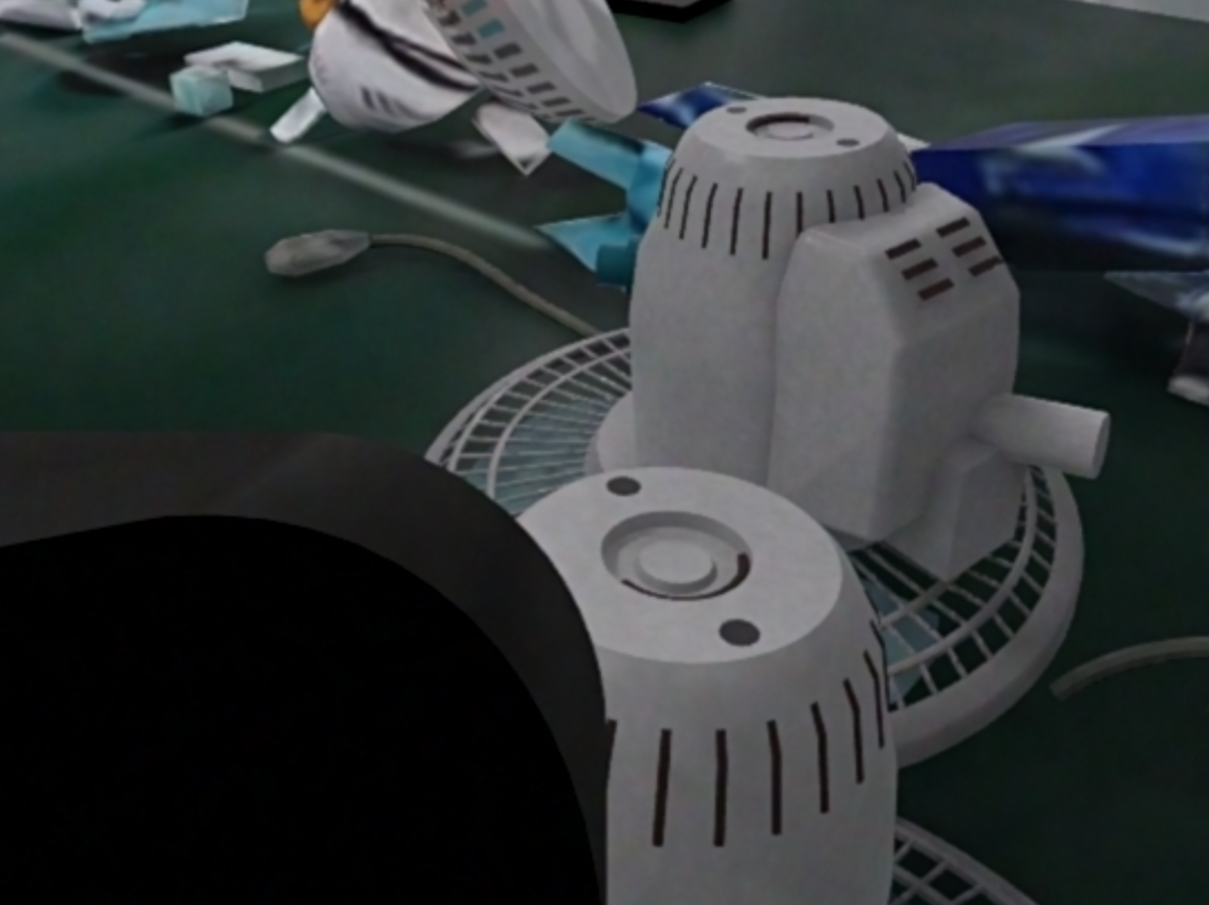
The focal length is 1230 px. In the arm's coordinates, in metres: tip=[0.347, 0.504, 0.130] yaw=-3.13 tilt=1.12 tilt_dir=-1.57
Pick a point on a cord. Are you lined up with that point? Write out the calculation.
Cord: pixel (1064, 687)
Going straight down, the gripper lands: below the picture
Offset right in the picture ≈ 0.129 m
Offset up in the picture ≈ 0.174 m
Picture right, in the arm's axes = (cos(yaw), sin(yaw)) = (cos(-3.13), sin(-3.13)) = (-1.000, -0.012)
Picture up, in the arm's axes = (-sin(yaw), cos(yaw)) = (0.012, -1.000)
Move = offset right * picture right + offset up * picture up = 0.129 * (-1.000, -0.012) + 0.174 * (0.012, -1.000) = (-0.127, -0.176) m
Goal = tip + move = (0.347, 0.504) + (-0.127, -0.176) = (0.220, 0.328) m
Distance to move = sqrt((-0.127)^2 + (-0.176)^2) = 0.217 m
Lined up (within 0.02 m)? 0.217 >= 0.02, so no
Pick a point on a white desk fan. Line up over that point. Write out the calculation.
White desk fan: pixel (816, 246)
Going straight down, the gripper lands: below the picture
Offset right in the picture ≈ 0.054 m
Offset up in the picture ≈ 0.212 m
Picture right, in the arm's axes = (cos(yaw), sin(yaw)) = (cos(-3.13), sin(-3.13)) = (-1.000, -0.012)
Picture up, in the arm's axes = (-sin(yaw), cos(yaw)) = (0.012, -1.000)
Move = offset right * picture right + offset up * picture up = 0.054 * (-1.000, -0.012) + 0.212 * (0.012, -1.000) = (-0.051, -0.213) m
Goal = tip + move = (0.347, 0.504) + (-0.051, -0.213) = (0.296, 0.291) m
Distance to move = sqrt((-0.051)^2 + (-0.213)^2) = 0.219 m
Lined up before moving (within 0.02 m)? 0.219 >= 0.02, so no
